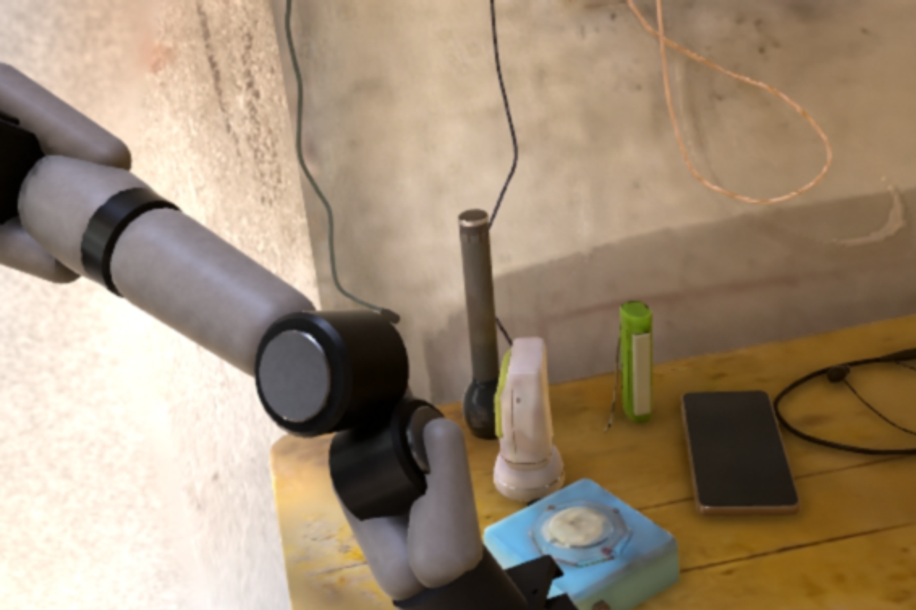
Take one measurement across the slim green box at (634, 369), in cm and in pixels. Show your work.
True size ≈ 10.6 cm
Endpoints: (628, 417), (643, 302)
Size in the image = √((643 − 628)² + (417 − 302)²) = 116 px
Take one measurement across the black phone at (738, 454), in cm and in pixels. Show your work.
True size ≈ 7.9 cm
Endpoints: (689, 462), (784, 447)
Size in the image = √((784 − 689)² + (462 − 447)²) = 96 px
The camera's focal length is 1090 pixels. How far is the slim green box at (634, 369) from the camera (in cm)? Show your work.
Distance = focal length × true size / size in the image = 1090 × 10.6 / 116 = 99.6 cm
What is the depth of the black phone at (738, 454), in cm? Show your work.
Distance = focal length × true size / size in the image = 1090 × 7.9 / 96 = 89.7 cm
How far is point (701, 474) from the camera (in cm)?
86.5
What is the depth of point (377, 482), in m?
0.554
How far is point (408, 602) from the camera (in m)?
0.555
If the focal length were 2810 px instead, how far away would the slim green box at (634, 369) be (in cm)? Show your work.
Distance = focal length × true size / size in the image = 2810 × 10.6 / 116 = 256.8 cm
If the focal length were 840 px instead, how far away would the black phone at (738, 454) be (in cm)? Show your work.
Distance = focal length × true size / size in the image = 840 × 7.9 / 96 = 69.1 cm
